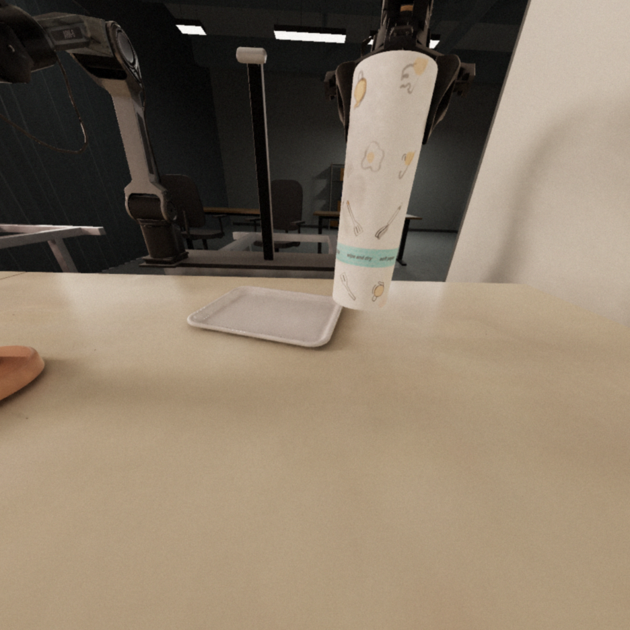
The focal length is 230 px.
Q: From where this photo was taken, how far away is the white paper towel roll at pixel x=388, y=99? [cm] Just the number.
A: 20.5
Q: Could you estimate how far the wooden paper towel holder at pixel x=16, y=362 is from the camera? [cm] Just the number.
A: 27.8
Q: In this image, which is closer: the surface at x=479, y=402 or the surface at x=580, y=85?
A: surface at x=479, y=402
Q: Now find how far the white tray at pixel x=274, y=305 is from the white paper towel roll at pixel x=388, y=99. [cm] Just the number.
A: 36.2
